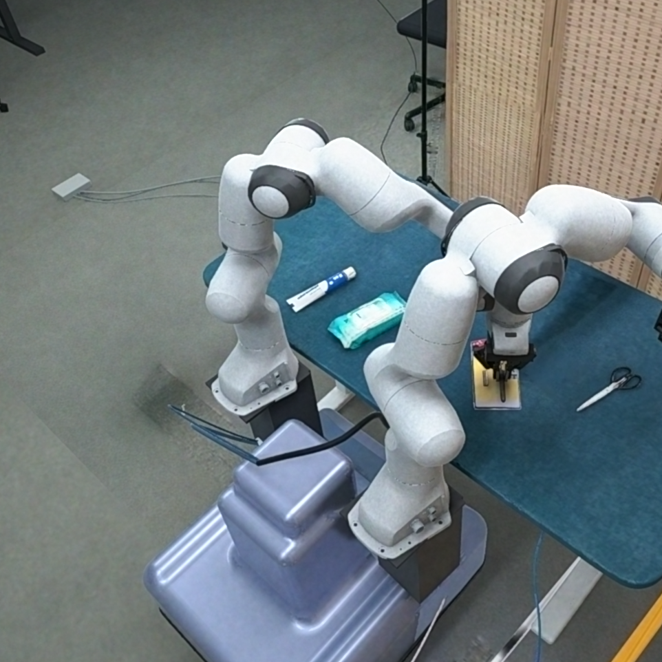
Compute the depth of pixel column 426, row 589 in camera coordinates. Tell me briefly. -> Depth: 5.6ft.
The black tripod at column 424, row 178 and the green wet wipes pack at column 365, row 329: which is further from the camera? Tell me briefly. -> The black tripod, by depth.
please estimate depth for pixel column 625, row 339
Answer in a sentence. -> That's 5.8ft.
